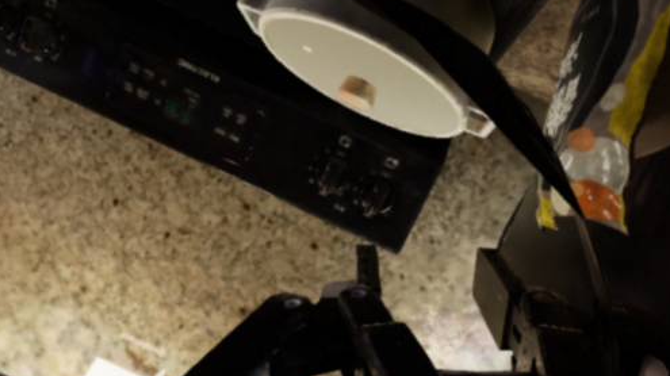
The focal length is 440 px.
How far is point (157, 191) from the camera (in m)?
0.746
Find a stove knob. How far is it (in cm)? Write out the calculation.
Pixel: (372, 200)
Edges: (364, 209), (389, 184)
Span in the image = √((389 − 364)² + (209 − 184)²) = 35 px
Real span ≈ 5.0 cm
Depth = focal length × real span / span in the image = 440 × 5.0 / 35 = 62.9 cm
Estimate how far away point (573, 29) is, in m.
0.318
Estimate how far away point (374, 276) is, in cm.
14.2
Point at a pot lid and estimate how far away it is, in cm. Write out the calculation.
Pixel: (371, 81)
Edges: (259, 21), (466, 124)
Span in the image = √((466 − 259)² + (124 − 21)²) = 231 px
Real span ≈ 23.3 cm
Depth = focal length × real span / span in the image = 440 × 23.3 / 231 = 44.4 cm
